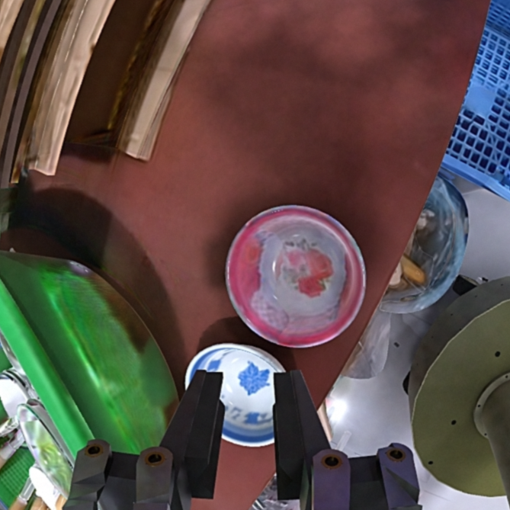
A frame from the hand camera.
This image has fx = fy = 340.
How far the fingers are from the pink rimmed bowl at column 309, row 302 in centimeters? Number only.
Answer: 9.7
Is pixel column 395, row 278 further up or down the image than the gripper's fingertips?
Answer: up
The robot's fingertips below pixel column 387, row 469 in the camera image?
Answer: no
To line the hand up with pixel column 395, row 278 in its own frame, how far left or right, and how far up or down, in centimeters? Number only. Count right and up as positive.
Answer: (23.1, -4.8)
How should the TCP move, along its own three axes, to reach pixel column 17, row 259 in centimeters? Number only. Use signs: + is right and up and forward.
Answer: (-17.2, 4.9, 7.3)
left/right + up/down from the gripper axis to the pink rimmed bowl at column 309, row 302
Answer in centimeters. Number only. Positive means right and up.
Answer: (3.9, 1.4)
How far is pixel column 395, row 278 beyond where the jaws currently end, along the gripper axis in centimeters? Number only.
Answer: 38.3
